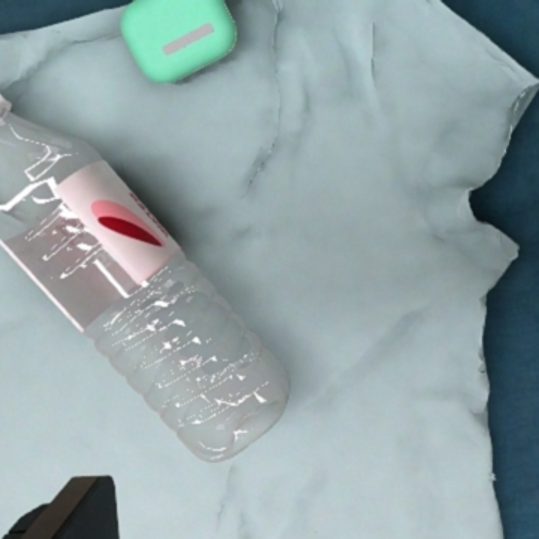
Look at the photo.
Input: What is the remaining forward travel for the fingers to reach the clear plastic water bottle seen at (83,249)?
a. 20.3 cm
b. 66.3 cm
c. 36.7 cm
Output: a.
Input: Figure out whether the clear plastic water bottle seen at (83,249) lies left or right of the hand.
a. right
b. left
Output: b.
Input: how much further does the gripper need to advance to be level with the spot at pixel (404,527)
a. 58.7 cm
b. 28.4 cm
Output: b.
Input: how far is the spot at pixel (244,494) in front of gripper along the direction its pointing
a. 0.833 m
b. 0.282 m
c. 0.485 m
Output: b.
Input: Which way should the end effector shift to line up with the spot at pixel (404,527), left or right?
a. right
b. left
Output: a.
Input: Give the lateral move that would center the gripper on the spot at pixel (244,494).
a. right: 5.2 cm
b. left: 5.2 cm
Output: b.
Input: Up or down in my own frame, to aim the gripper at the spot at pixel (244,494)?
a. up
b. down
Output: b.
